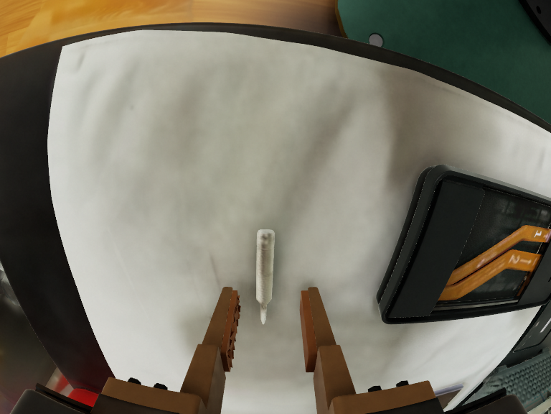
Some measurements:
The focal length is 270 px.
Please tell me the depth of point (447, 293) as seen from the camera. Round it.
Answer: 12 centimetres
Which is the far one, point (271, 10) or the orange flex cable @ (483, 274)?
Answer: Point (271, 10)
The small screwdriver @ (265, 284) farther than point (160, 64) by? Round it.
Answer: 3 centimetres
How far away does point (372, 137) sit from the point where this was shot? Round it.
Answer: 10 centimetres
